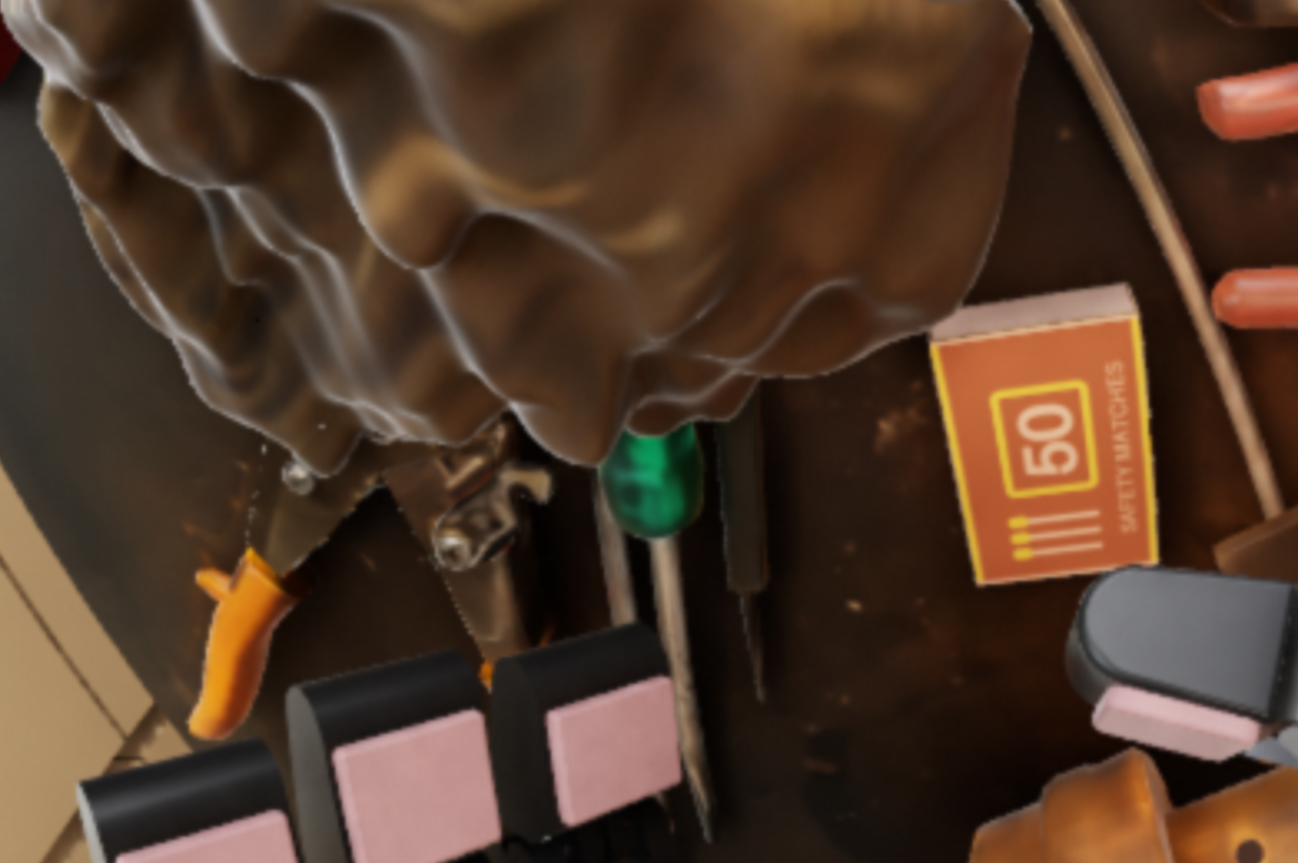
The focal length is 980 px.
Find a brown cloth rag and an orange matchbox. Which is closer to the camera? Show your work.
Brown cloth rag: at (652, 151), depth ≈ 11.4 cm
Orange matchbox: at (1083, 479), depth ≈ 18.9 cm
Depths: 11.4 < 18.9
Answer: brown cloth rag
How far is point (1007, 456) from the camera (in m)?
0.189
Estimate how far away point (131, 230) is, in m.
0.157
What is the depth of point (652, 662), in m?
0.157
